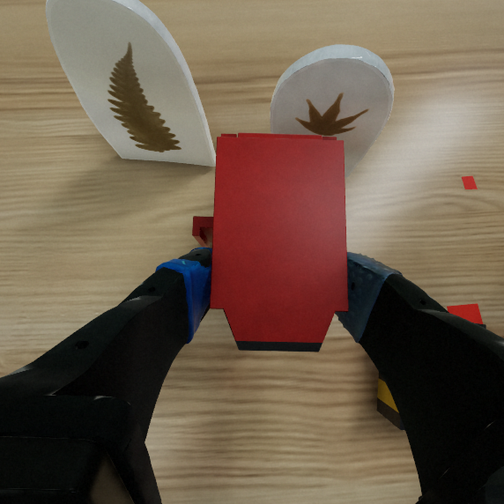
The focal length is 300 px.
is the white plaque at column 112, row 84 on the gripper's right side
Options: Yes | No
No
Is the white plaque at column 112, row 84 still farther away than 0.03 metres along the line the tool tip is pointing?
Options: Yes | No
Yes
